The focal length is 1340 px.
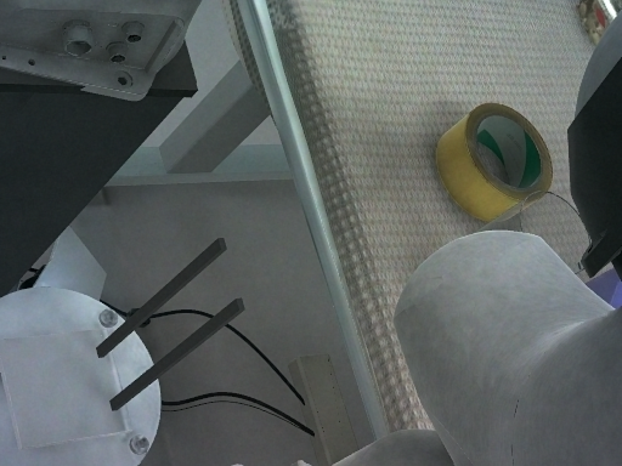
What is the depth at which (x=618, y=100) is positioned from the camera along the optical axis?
39.8cm

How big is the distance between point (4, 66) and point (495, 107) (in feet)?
1.55

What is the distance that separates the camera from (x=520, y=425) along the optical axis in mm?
512

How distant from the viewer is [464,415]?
0.64 m

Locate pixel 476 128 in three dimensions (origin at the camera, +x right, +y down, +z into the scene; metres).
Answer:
(0.154, -0.097, 1.245)

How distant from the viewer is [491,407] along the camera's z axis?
60.5 centimetres

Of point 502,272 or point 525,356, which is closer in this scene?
point 525,356

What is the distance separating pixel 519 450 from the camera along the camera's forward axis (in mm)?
512

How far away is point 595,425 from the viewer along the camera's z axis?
439 millimetres

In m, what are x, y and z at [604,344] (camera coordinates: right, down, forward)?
(0.100, 0.038, 0.458)

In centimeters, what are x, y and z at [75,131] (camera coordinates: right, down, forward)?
(-20.6, -8.9, 117.6)

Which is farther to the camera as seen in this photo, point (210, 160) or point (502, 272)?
point (210, 160)

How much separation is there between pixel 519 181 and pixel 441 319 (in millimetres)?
629

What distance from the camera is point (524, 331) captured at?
0.63 metres

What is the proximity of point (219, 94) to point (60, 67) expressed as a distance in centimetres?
78.5

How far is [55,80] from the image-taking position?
41.70 inches

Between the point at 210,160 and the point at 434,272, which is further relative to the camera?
the point at 210,160

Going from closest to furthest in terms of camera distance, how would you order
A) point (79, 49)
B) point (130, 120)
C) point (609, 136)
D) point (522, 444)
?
point (609, 136)
point (522, 444)
point (79, 49)
point (130, 120)

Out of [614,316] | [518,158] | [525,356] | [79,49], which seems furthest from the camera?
[518,158]

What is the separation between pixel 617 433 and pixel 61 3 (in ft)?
2.26

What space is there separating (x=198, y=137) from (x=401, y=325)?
3.958 feet

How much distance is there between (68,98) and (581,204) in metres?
0.75

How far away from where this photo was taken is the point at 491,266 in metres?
0.69
